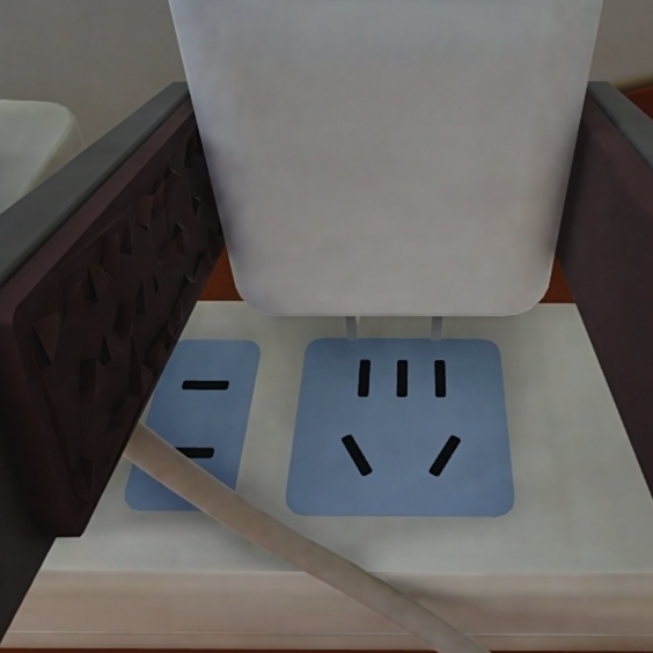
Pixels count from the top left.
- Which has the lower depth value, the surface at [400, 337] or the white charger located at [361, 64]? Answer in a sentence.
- The white charger located at [361, 64] is in front.
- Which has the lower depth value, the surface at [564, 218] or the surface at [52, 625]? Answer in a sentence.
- The surface at [564, 218] is in front.
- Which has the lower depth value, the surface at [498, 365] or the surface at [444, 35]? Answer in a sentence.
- The surface at [444, 35] is in front.
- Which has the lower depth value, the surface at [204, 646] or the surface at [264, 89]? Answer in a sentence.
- The surface at [264, 89] is in front.
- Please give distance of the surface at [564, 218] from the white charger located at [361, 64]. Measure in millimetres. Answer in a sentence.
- My estimate is 33 mm.
